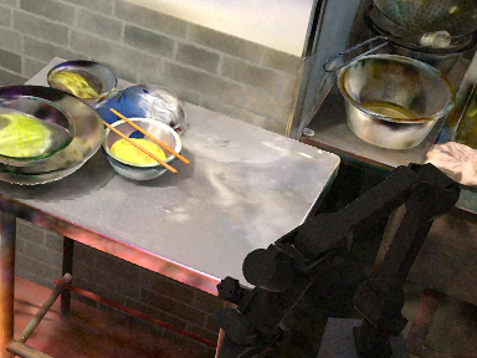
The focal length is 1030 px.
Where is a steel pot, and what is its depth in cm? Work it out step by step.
Location: (369, 83)
Edges: (345, 101), (455, 101)
Size in pixels = 455 − 345 = 110 px
Real size ≈ 25.0 cm
Distance = focal length × real size ÷ size in pixels = 1030 × 25.0 ÷ 110 = 234.1 cm
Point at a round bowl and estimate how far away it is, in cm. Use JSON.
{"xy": [144, 175], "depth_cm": 216.0}
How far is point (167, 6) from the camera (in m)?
2.323
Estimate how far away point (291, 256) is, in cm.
156.1
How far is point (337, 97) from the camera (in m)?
2.553
